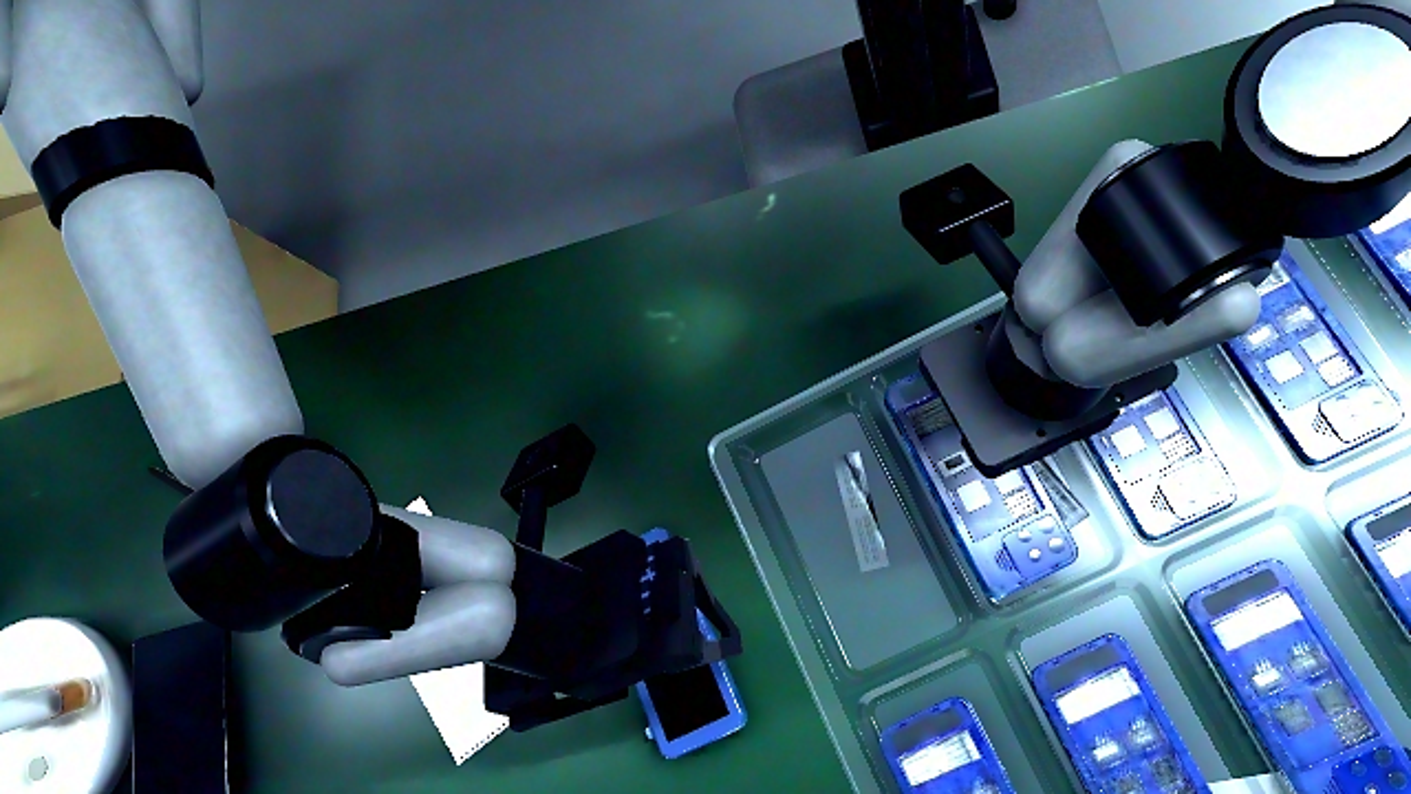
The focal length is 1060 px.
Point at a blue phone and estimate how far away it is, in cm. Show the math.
Pixel: (1105, 733)
Edges: (1071, 759), (1163, 707)
Size in the image = √((1163 - 1071)² + (759 - 707)²) = 106 px
True size ≈ 5.5 cm
Distance = focal length · true size / size in the image = 1060 · 5.5 / 106 = 55.0 cm
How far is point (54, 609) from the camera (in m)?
0.780
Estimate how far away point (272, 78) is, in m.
1.867
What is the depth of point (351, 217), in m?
1.745
